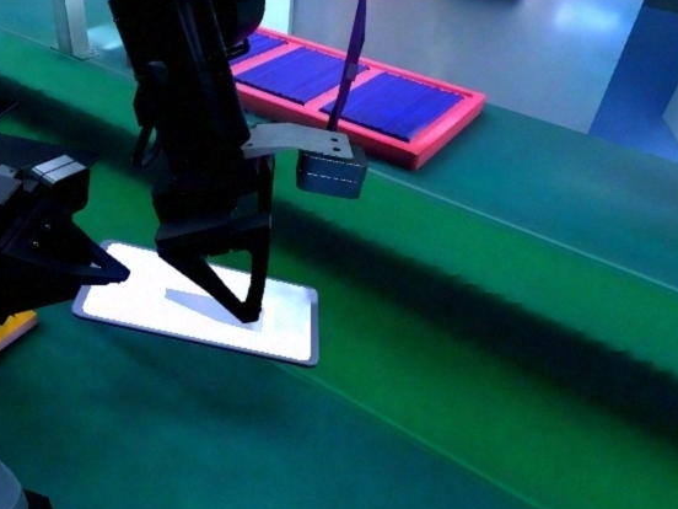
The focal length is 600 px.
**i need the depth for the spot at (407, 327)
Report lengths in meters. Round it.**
0.64m

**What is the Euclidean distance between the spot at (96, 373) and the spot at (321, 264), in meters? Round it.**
0.28m

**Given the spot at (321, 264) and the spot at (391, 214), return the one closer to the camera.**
the spot at (321, 264)

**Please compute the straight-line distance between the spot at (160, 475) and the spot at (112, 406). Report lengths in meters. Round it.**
0.08m

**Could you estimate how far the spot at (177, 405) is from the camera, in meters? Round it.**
0.52m

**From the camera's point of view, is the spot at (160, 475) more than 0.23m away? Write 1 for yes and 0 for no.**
1

